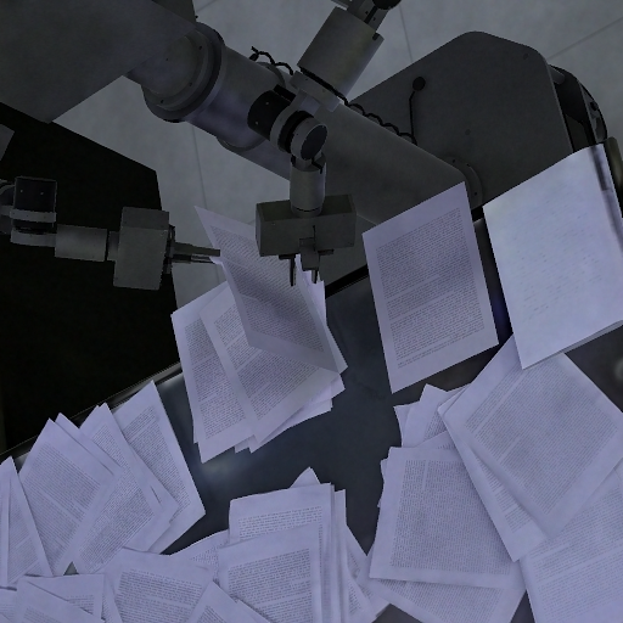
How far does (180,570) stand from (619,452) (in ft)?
2.812

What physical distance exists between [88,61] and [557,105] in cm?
100.8

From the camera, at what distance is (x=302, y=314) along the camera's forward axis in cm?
368.7

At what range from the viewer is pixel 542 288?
3.469 m

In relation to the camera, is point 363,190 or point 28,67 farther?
point 363,190

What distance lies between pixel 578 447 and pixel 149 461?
2.872ft

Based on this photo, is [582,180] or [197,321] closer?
[582,180]

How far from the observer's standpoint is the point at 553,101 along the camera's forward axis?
4.042 meters

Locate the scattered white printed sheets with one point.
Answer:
(119,477)

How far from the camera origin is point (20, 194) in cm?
354.3

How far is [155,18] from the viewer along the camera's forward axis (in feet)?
10.934

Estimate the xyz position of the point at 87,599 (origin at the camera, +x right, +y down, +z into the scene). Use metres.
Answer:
(-0.389, 0.499, 3.902)

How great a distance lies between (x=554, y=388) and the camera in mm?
3418

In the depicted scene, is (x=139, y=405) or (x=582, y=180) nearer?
(x=582, y=180)

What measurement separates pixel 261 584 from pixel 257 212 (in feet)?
2.172

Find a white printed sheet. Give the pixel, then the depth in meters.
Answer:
(262, 290), 3.646 meters

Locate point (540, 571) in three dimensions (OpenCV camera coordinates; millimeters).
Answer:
(341, 386, 3342)

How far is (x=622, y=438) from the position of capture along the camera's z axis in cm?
331.6

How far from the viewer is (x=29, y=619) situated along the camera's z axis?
13.038 ft
